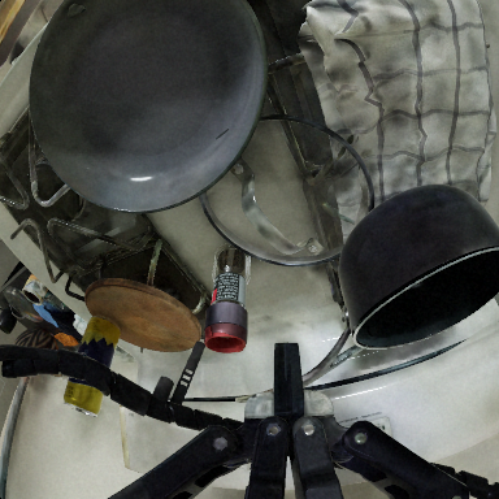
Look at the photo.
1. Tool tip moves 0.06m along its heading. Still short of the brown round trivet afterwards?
Yes
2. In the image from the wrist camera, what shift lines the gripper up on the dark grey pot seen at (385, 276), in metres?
0.070m to the right; 0.009m up
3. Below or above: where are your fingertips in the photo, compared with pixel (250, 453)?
Above
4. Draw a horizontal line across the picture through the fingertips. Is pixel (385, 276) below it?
No
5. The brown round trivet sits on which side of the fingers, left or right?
Left
